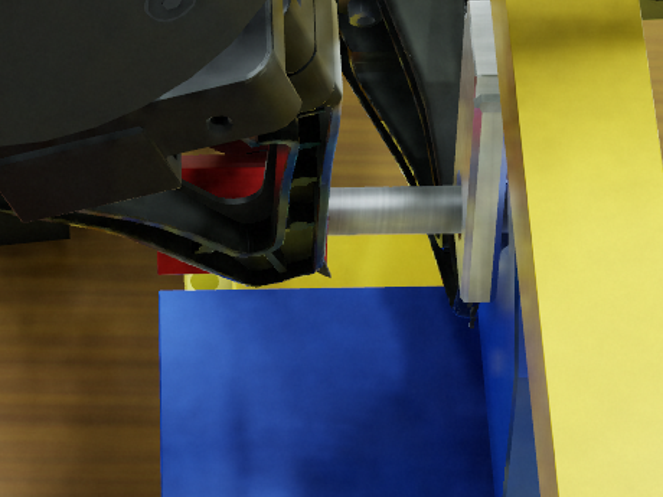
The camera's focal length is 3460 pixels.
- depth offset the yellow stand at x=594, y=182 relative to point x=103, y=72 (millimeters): 107
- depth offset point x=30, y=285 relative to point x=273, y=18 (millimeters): 335
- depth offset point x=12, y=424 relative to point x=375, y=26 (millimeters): 125
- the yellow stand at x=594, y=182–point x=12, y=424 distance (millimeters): 303
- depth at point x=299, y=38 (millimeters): 475
